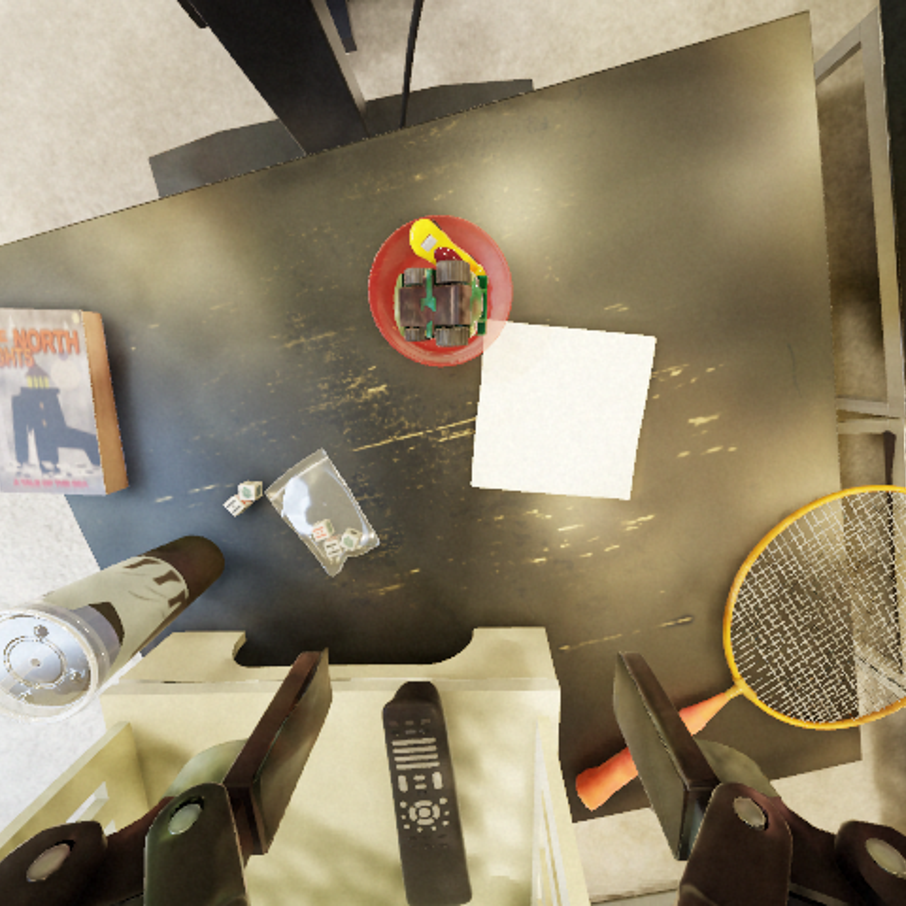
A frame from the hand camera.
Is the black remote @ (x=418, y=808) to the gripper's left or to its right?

left

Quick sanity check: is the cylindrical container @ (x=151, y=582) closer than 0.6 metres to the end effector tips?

Yes

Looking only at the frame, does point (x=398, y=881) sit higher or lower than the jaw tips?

Lower

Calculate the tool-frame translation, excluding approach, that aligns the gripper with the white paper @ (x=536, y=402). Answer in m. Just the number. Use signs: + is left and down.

(-0.06, -0.06)

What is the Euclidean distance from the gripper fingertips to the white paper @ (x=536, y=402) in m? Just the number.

0.29

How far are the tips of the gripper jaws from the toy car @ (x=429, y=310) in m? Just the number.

0.27

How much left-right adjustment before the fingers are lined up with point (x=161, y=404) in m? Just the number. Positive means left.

0.31

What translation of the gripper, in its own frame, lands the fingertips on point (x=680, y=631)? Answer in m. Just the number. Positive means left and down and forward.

(-0.23, 0.20, 0.27)

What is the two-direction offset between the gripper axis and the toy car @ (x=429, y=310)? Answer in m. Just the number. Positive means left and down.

(0.04, -0.14)

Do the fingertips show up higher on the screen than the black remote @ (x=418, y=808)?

Yes

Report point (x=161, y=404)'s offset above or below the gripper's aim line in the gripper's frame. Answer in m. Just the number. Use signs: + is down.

-0.06

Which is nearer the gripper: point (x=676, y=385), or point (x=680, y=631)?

point (x=676, y=385)

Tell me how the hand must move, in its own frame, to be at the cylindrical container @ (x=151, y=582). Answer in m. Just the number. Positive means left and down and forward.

(0.28, 0.09, 0.18)

